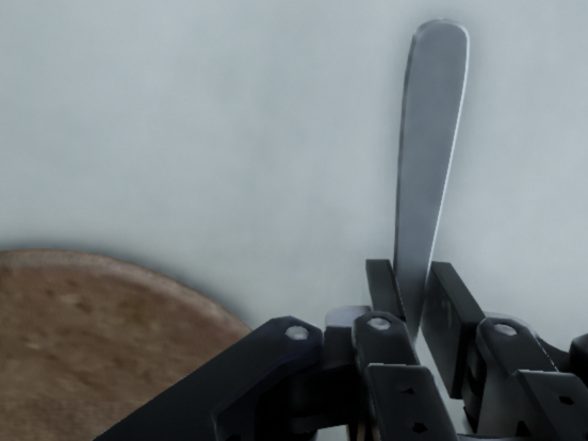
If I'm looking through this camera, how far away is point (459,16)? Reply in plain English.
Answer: The distance between the lens and point (459,16) is 0.152m.
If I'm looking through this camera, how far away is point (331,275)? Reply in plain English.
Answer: The distance between the lens and point (331,275) is 0.195m.
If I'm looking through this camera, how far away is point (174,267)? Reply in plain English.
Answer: The distance between the lens and point (174,267) is 0.196m.
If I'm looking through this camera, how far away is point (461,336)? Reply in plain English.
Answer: The distance between the lens and point (461,336) is 0.135m.
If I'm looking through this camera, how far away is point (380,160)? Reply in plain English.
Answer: The distance between the lens and point (380,160) is 0.173m.
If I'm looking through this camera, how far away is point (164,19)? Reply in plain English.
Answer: The distance between the lens and point (164,19) is 0.155m.
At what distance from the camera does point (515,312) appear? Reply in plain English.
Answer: The scene depth at point (515,312) is 0.199m.
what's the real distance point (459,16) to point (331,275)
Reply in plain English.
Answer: A string stretched from point (459,16) to point (331,275) would measure 0.092m.
